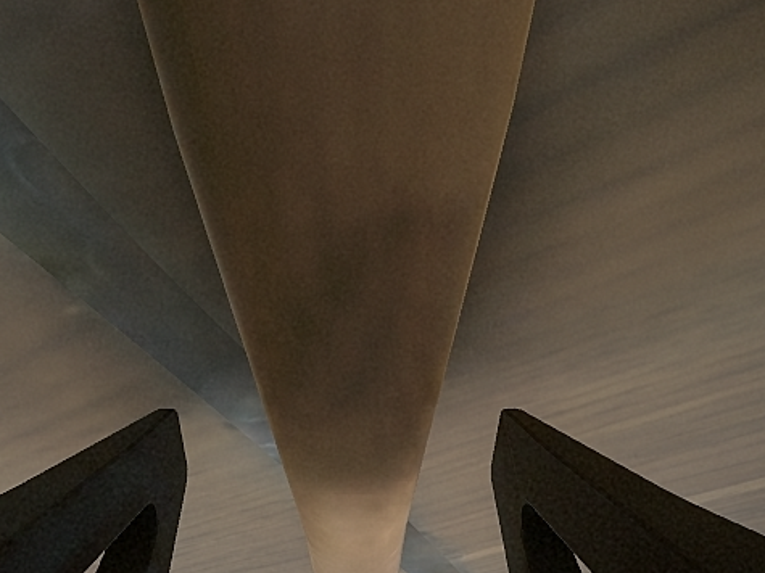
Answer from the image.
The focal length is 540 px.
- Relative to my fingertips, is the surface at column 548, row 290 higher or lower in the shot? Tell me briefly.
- In the shot, the surface at column 548, row 290 appears higher than the fingertips.
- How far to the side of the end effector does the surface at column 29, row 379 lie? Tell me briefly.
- Looks like 56 millimetres to the left.
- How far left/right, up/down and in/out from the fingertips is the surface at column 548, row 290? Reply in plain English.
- Roughly 36 millimetres to the right, 20 millimetres up and 15 millimetres forward.
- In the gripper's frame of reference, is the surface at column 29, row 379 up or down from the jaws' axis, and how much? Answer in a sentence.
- Jog 4 millimetres up.
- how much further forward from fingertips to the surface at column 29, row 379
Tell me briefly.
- The surface at column 29, row 379: 12 millimetres.
